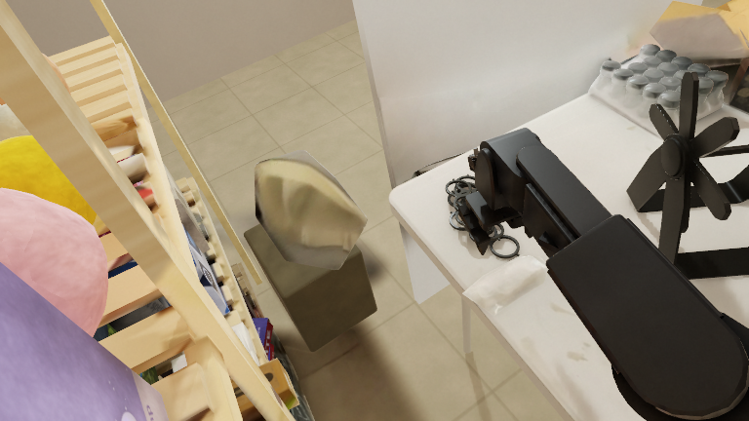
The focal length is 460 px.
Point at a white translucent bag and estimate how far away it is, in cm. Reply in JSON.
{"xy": [522, 274], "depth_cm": 82.4}
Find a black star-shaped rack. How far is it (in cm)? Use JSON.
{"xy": [675, 163], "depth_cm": 71.3}
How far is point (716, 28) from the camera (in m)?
1.017
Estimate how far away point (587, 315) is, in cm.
38.9
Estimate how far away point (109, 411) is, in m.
0.310
